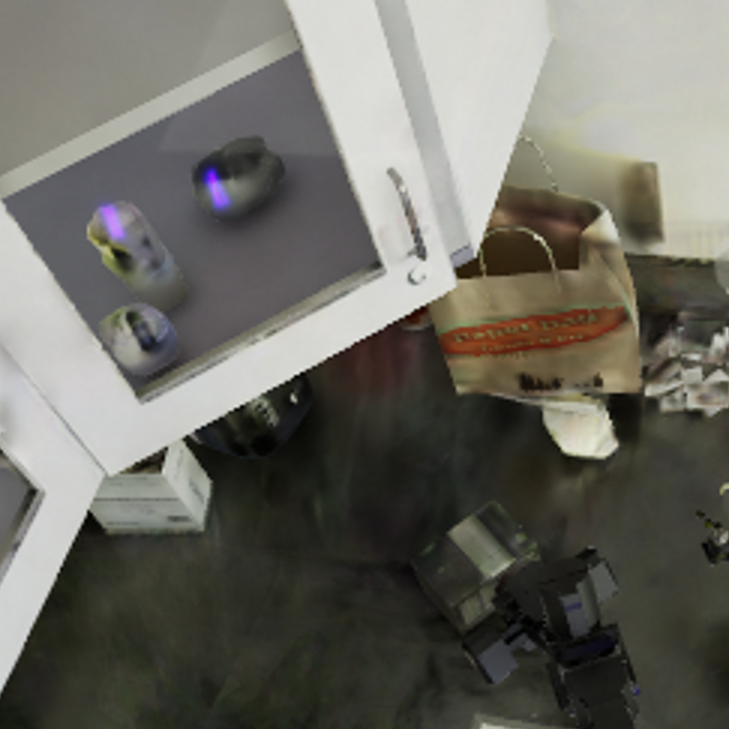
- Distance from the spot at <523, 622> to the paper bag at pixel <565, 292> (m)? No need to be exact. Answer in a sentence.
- Measured in 3D, the distance from the paper bag at pixel <565, 292> to the spot at <523, 622> is 0.4 m.
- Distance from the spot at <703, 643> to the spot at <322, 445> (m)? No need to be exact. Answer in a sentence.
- Measured in 3D, the distance from the spot at <322, 445> to the spot at <703, 643> is 0.6 m.
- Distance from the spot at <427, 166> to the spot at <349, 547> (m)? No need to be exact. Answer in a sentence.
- Measured in 3D, the distance from the spot at <349, 547> to the spot at <427, 166> is 0.6 m.
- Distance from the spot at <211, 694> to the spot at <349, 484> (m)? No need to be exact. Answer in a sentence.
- Measured in 3D, the distance from the spot at <349, 484> to the spot at <211, 694> is 0.3 m.
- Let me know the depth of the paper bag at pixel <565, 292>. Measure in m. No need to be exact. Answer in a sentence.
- From where the picture was taken, the paper bag at pixel <565, 292> is about 1.5 m away.
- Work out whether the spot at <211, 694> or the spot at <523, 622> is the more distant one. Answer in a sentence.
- Given the spot at <211, 694> and the spot at <523, 622>, the farther one from the lens is the spot at <211, 694>.
